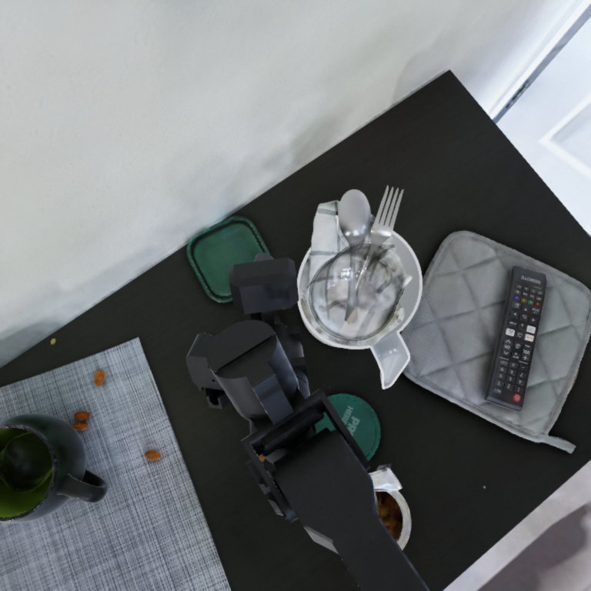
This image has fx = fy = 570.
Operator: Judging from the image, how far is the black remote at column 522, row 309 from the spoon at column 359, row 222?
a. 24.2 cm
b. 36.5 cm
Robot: a
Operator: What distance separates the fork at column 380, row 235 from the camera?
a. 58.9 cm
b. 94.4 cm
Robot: a
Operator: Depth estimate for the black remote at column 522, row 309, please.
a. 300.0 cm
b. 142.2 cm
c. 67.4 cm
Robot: c
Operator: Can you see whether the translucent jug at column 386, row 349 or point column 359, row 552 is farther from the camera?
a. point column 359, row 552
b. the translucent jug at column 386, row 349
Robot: b
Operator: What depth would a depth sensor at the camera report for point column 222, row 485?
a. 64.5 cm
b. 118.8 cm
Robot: a
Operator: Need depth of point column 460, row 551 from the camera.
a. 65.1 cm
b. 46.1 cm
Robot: a
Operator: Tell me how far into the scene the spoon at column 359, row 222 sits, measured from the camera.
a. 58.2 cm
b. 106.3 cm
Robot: a
